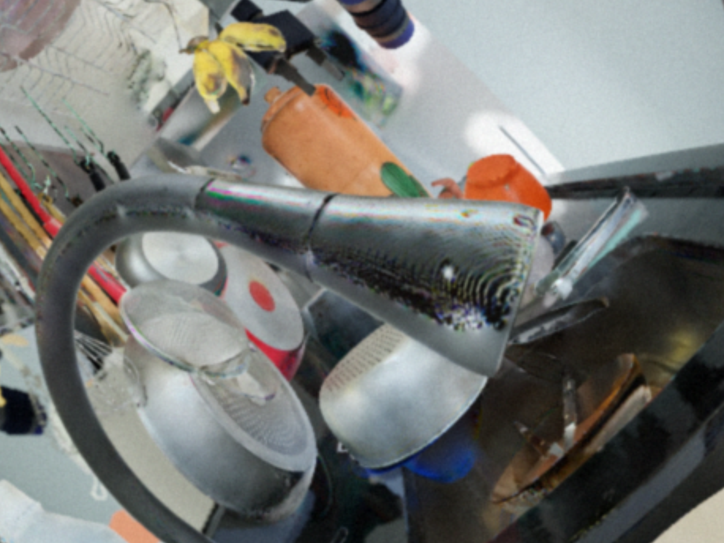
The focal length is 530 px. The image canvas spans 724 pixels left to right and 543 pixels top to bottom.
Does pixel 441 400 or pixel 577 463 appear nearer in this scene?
pixel 577 463

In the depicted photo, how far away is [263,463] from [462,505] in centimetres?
25.9

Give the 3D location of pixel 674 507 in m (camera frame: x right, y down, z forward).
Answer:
(0.183, 0.136, 0.247)

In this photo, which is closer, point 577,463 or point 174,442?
point 577,463

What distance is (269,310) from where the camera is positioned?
0.706 metres

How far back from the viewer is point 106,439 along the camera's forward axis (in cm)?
26.3

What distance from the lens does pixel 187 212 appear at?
15.8 cm

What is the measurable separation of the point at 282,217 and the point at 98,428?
0.196m

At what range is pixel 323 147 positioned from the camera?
967 millimetres

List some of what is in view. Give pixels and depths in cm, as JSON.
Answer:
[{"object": "mesh strainer", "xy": [209, 341], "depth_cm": 43.9}]

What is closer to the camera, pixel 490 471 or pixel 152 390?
pixel 152 390

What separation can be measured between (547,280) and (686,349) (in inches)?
7.46

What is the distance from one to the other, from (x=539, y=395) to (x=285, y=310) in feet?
1.217

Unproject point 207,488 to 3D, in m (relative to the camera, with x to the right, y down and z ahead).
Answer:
(-0.127, 0.176, 0.392)

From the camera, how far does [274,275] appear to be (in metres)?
0.783

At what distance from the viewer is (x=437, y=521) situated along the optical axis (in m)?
0.466

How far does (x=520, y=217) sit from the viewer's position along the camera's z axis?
0.122 meters

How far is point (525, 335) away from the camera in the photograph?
0.529m
